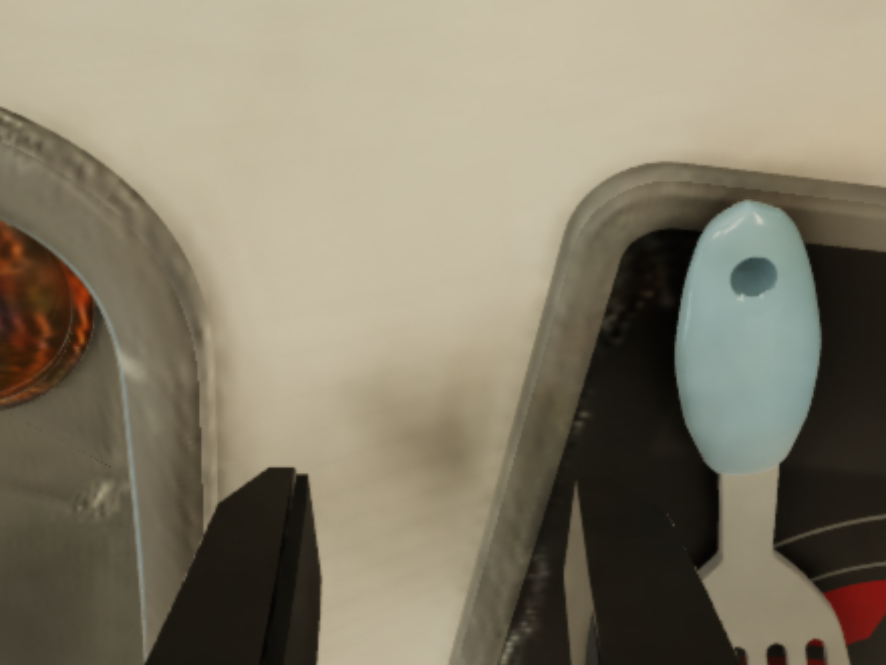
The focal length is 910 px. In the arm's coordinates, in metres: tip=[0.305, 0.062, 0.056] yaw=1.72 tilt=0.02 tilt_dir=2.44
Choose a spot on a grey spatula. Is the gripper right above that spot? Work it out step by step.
Grey spatula: pixel (735, 335)
Spot straight below the gripper: (441, 381)
Offset right in the picture ≈ 0.040 m
Offset up in the picture ≈ 0.022 m
Picture right, in the arm's axes = (cos(yaw), sin(yaw)) = (cos(1.72), sin(1.72)) = (-0.149, 0.989)
Picture up, in the arm's axes = (-sin(yaw), cos(yaw)) = (-0.989, -0.149)
Move = offset right * picture right + offset up * picture up = 0.040 * (-0.149, 0.989) + 0.022 * (-0.989, -0.149) = (-0.028, 0.036) m
New position = tip + move = (0.305, 0.062) + (-0.028, 0.036) = (0.277, 0.098) m
Length of the move = sqrt((-0.028)^2 + 0.036^2) = 0.046 m
Lined up (within 0.02 m)? 0.046 >= 0.02, so no
